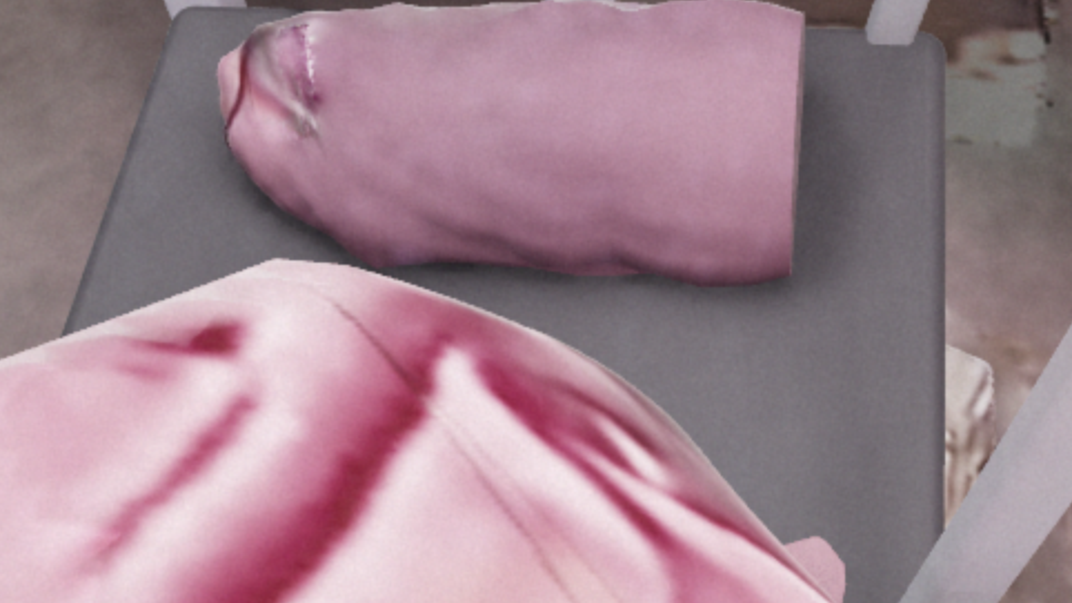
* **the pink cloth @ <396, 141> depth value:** 73.7 centimetres
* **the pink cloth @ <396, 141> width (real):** 11.4 centimetres
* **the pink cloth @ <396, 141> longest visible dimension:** 24.9 centimetres
